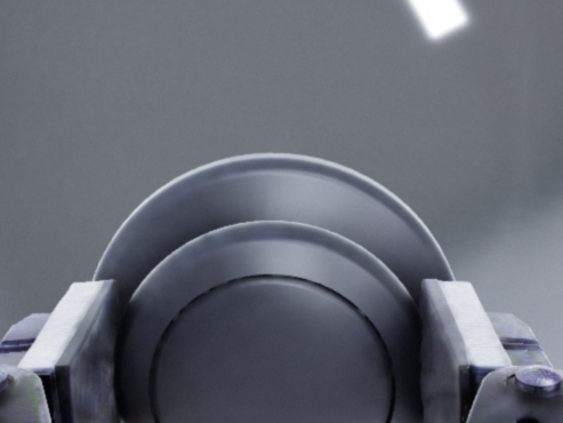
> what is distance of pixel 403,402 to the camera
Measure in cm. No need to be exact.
It's about 15 cm away.
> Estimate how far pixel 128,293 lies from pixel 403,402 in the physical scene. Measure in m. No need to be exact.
Roughly 0.04 m in a straight line.
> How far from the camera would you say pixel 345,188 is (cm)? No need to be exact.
16 cm, roughly.
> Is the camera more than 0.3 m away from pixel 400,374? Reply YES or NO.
NO
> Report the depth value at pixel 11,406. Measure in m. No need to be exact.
Roughly 0.11 m.
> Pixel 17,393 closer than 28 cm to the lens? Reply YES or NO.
YES
